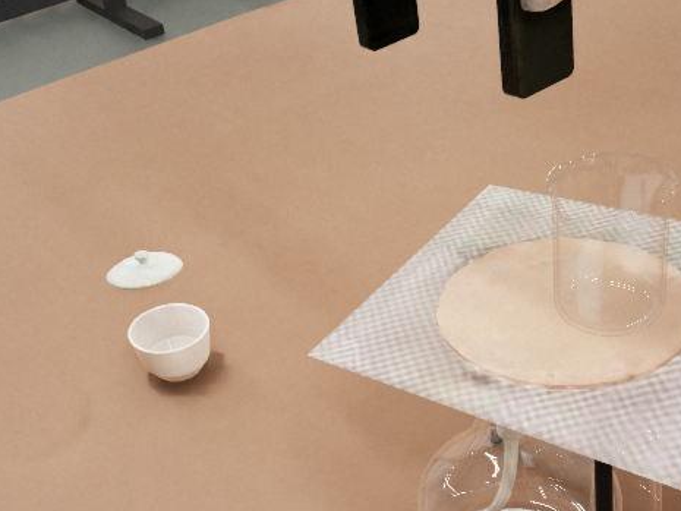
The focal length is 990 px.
Input: How far into the scene is the crucible located at (179, 337), counting from the camera? Give it in millimeters. Digits only.
Output: 536
Input: What's the camera's distance to the beaker located at (620, 186)? Give it in millimeters. Digits only.
Output: 318
Input: Does the camera see the spot at (513, 2) from a shorter distance than the spot at (145, 109)?
Output: Yep
